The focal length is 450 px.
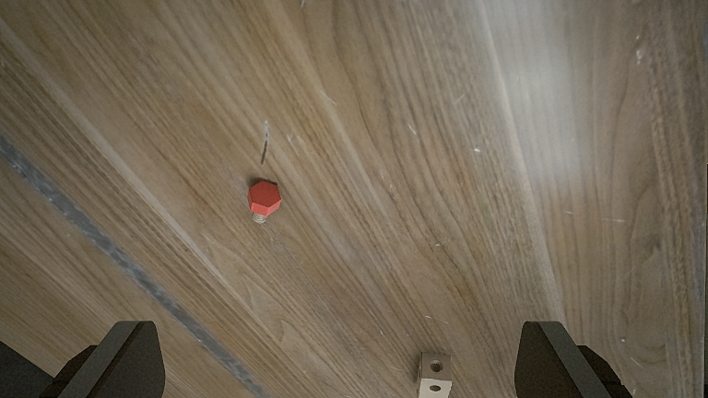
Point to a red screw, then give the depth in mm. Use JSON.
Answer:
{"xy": [261, 195], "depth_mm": 331}

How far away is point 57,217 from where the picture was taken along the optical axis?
39.6 centimetres

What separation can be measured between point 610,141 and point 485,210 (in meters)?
0.094

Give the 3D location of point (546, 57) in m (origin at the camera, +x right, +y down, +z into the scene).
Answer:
(0.113, -0.083, 0.261)

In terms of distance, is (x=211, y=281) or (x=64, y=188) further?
(x=211, y=281)

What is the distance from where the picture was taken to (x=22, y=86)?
315mm

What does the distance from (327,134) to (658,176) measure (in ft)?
0.742

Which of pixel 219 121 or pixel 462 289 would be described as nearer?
pixel 219 121

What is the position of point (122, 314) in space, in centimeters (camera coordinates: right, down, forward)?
(-24.9, 12.4, 47.9)

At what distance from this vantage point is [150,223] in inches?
15.22

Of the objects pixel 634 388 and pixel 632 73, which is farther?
pixel 634 388

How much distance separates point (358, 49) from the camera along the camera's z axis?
0.889 ft

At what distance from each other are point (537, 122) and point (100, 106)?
0.301 metres

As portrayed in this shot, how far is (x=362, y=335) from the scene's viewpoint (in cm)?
45.2

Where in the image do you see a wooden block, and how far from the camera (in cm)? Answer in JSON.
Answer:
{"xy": [432, 383], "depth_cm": 43.7}

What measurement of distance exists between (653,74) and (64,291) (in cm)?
54.5

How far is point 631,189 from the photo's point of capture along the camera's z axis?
0.309m

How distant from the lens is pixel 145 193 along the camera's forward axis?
1.200 ft

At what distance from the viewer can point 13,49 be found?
298 millimetres
